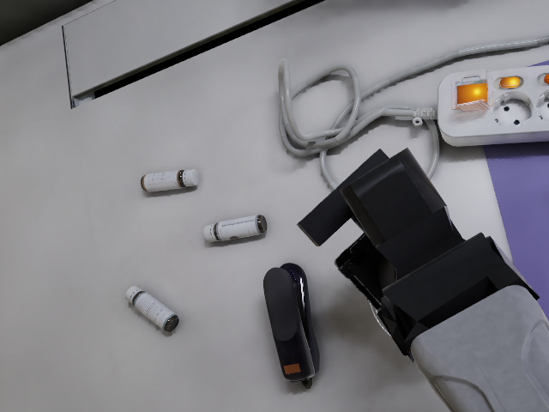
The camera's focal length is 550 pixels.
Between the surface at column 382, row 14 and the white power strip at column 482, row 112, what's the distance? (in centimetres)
approximately 20.1 cm
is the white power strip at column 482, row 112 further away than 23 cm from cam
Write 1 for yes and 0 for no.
1
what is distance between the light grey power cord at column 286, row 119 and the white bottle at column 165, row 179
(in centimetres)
approximately 17.9 cm
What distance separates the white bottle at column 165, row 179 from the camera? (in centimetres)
approximately 72.9 cm
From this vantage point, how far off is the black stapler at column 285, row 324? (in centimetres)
approximately 59.2 cm
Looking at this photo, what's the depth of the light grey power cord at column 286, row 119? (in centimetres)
approximately 69.5 cm
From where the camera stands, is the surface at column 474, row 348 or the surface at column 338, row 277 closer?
the surface at column 474, row 348
